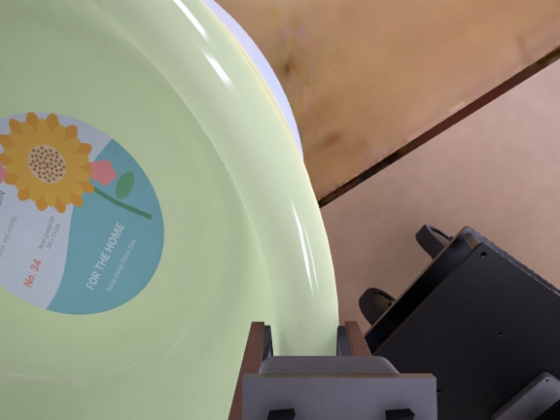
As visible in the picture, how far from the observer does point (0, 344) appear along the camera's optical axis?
30.5 centimetres

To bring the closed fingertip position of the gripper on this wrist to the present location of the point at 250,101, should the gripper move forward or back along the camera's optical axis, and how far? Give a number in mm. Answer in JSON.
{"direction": "back", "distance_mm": 33}

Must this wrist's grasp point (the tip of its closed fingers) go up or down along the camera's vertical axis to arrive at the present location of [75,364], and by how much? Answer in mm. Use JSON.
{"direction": "down", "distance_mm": 61}

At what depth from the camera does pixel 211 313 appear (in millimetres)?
279

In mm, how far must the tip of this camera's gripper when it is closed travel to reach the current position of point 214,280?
139

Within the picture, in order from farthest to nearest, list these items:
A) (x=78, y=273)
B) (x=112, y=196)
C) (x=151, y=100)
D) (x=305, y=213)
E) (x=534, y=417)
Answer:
(x=534, y=417), (x=78, y=273), (x=112, y=196), (x=151, y=100), (x=305, y=213)

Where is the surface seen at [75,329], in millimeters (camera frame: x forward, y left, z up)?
(304, 146, -85)

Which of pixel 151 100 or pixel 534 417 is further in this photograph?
pixel 534 417

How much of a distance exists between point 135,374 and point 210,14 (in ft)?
0.859

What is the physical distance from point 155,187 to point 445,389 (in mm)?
939

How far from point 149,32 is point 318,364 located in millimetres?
90

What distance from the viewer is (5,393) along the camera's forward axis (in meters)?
0.294

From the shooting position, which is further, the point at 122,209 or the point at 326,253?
the point at 122,209

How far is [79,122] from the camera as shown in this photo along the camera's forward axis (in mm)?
253

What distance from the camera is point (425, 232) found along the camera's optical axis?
1.121m

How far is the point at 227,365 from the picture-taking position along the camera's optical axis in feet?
0.794

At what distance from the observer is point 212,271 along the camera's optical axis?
27.6 cm

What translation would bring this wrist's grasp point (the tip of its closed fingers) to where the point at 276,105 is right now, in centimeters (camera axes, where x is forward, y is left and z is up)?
(2.0, 1.0, 9.2)

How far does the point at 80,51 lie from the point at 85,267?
5.45 inches

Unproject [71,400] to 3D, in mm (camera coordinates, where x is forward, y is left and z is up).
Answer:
(296, 146, -133)

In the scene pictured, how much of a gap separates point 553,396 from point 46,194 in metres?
1.084

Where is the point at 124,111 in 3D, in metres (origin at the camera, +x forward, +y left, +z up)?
(0.249, 0.091, 0.058)

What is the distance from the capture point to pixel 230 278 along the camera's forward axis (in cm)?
26.6

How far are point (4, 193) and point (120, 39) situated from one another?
138mm

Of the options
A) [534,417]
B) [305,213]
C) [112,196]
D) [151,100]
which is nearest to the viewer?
[305,213]

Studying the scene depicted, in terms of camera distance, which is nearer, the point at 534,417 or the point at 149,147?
the point at 149,147

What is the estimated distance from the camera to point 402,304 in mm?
1006
